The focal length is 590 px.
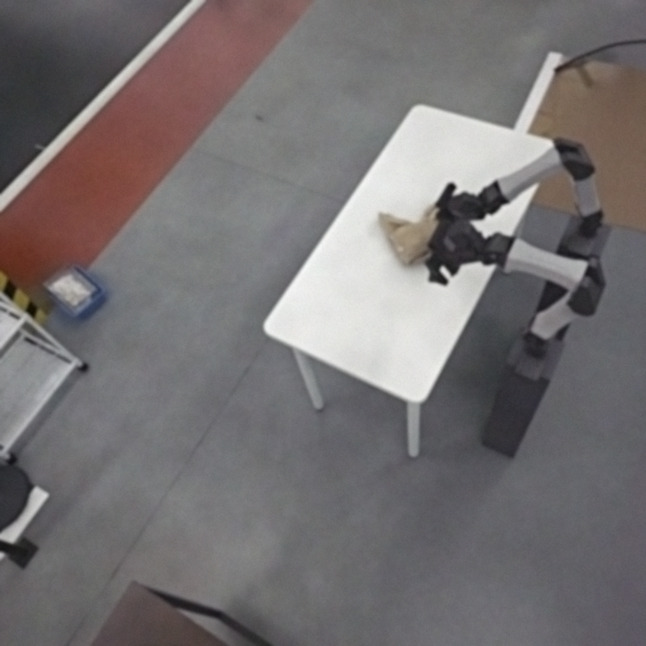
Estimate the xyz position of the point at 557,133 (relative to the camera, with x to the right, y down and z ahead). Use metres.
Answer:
(1.316, -1.064, 3.333)

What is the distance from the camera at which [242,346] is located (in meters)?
2.920

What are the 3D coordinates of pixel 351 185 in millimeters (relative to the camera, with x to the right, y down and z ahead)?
(162, -779, 3356)

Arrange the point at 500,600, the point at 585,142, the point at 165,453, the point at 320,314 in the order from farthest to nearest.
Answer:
the point at 585,142, the point at 165,453, the point at 500,600, the point at 320,314

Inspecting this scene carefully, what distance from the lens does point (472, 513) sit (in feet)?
7.802

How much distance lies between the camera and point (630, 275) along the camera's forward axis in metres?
2.821

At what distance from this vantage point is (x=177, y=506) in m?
2.559

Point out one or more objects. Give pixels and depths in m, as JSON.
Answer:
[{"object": "rack", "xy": [55, 378], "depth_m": 2.873}]

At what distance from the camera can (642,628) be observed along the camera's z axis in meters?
2.103

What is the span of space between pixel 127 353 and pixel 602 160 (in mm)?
2695

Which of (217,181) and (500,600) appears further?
(217,181)

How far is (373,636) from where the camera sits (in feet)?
7.238

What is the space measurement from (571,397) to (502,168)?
1.040 metres

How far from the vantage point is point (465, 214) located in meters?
1.815

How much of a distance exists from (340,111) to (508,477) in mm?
2395

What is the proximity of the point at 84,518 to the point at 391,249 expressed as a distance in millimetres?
1764

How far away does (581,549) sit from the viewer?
2.257 meters

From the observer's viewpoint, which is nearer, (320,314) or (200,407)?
(320,314)
